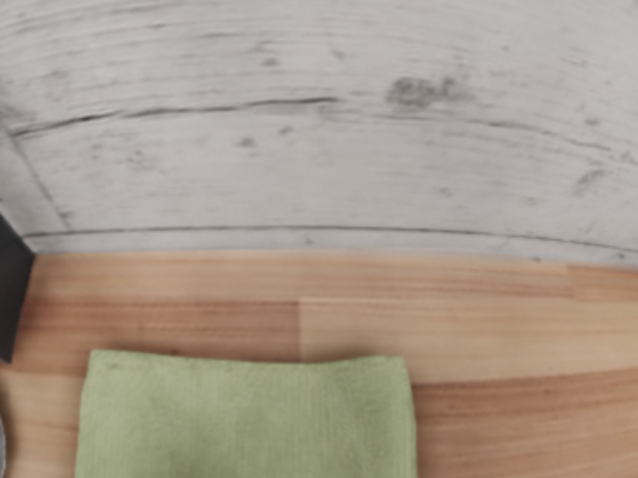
1. Is the point at (x=290, y=257) at a shallower depth than the point at (x=241, y=376)? (Y/N)
N
2. Does the gap between the lens and the point at (x=165, y=416) exceed 2 inches? (Y/N)
Y
3. Compare the depth of the point at (x=538, y=305) and the point at (x=396, y=376). Which is farther? Answer in a sentence.
Between the point at (x=538, y=305) and the point at (x=396, y=376), the one lying at greater depth is the point at (x=538, y=305).
